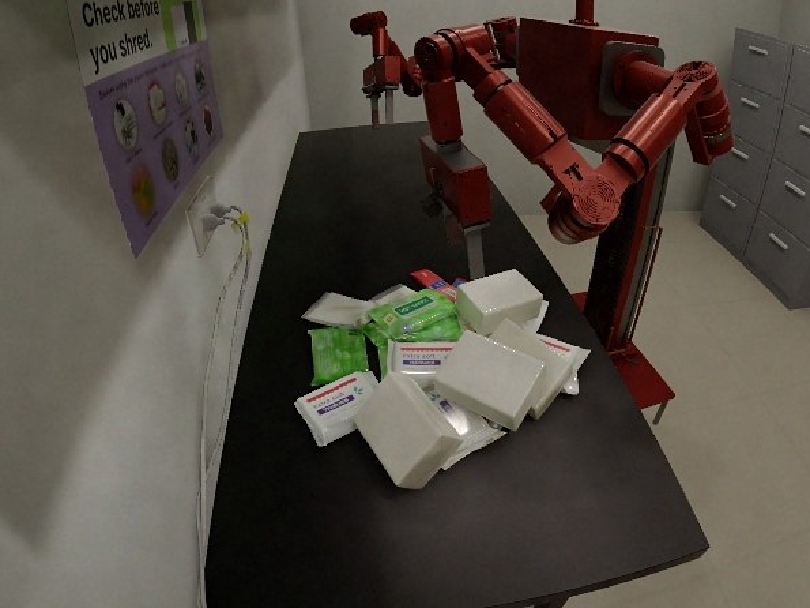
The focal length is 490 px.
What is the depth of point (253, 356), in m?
0.777
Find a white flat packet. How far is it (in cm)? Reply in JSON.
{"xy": [331, 308], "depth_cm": 84.6}
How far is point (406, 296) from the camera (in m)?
0.868
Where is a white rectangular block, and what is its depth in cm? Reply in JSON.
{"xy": [390, 428], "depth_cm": 57.1}
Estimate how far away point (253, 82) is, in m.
1.002
